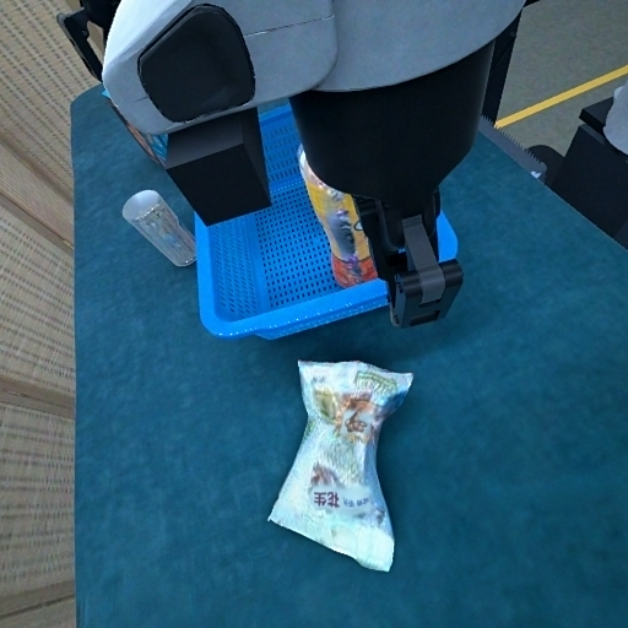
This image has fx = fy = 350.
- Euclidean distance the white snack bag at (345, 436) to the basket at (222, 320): 0.165 meters.
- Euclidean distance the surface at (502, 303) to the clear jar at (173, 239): 0.444 meters.
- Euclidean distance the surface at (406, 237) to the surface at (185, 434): 0.373 meters.
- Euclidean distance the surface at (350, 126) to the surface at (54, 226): 1.405 meters.
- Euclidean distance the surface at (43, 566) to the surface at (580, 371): 1.273 meters.
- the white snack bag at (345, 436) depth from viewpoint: 0.312 meters.
